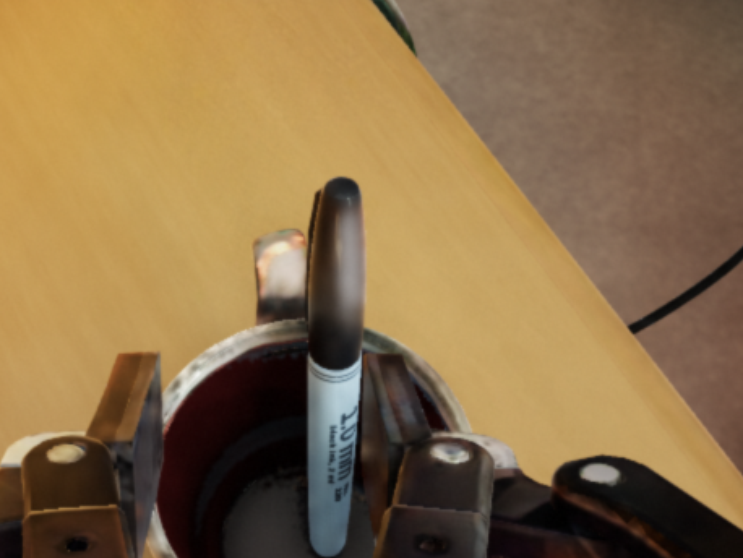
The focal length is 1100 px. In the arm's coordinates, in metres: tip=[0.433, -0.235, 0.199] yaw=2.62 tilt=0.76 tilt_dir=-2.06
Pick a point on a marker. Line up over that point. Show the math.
Marker: pixel (338, 453)
Spot straight below the gripper: (278, 553)
Error right in the picture ≈ 0.015 m
Error up in the picture ≈ 0.013 m
Picture right, in the arm's axes = (cos(yaw), sin(yaw)) = (cos(2.62), sin(2.62)) = (-0.867, 0.498)
Picture up, in the arm's axes = (-sin(yaw), cos(yaw)) = (-0.498, -0.867)
Move = error right * picture right + error up * picture up = 0.015 * (-0.867, 0.498) + 0.013 * (-0.498, -0.867) = (-0.019, -0.004) m
Target = tip + move = (0.433, -0.235) + (-0.019, -0.004) = (0.414, -0.239) m
Length of the move = sqrt((-0.019)^2 + (-0.004)^2) = 0.019 m
Already lined up (within 0.02 m)? 0.019 < 0.02, so yes
